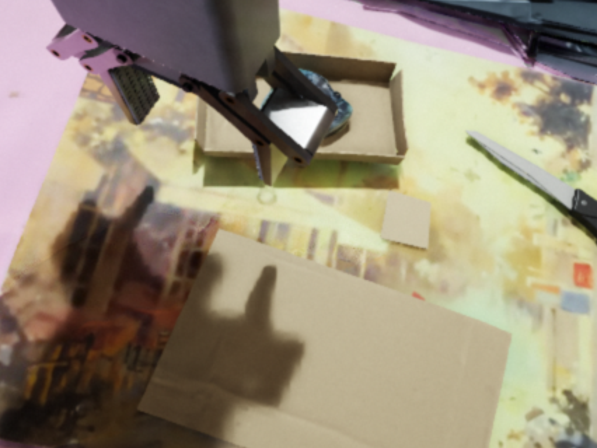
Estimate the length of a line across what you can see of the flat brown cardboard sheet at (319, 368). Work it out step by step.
Real span ≈ 20.6 cm
Opposite edges: (178, 318), (492, 429)
Span in pixels = √((492 - 178)² + (429 - 318)²) = 333 px
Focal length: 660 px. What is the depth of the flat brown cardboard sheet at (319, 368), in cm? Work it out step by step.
Depth = focal length × real span / span in pixels = 660 × 20.6 / 333 = 40.8 cm
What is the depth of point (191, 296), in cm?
41.0
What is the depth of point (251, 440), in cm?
38.2
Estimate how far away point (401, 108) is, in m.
0.463
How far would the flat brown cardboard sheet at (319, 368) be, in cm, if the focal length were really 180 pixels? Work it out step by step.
Depth = focal length × real span / span in pixels = 180 × 20.6 / 333 = 11.1 cm
